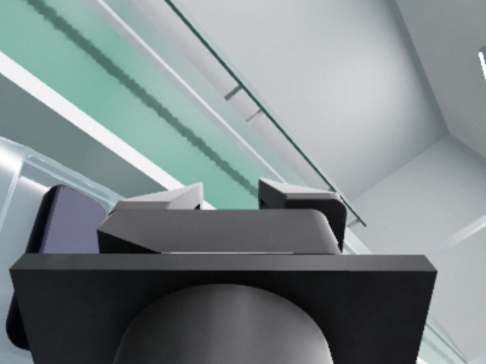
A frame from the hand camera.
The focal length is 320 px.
Q: left/right distance from the fingertips to point (83, 202)
[inches] Roughly is fine.
A: Left 5 inches.
Q: how far in front of the tool tip is point (83, 202), along the approach
[inches] Roughly is fine.
A: About 3 inches.
Q: Could you estimate how far point (177, 151) is from the fingertips of the gripper? [inches] Roughly is fine.
A: About 15 inches.
Q: How far above or below the gripper's pointing line is point (83, 202) in the wrist camera image? [inches] Roughly is fine.
A: Down 2 inches.
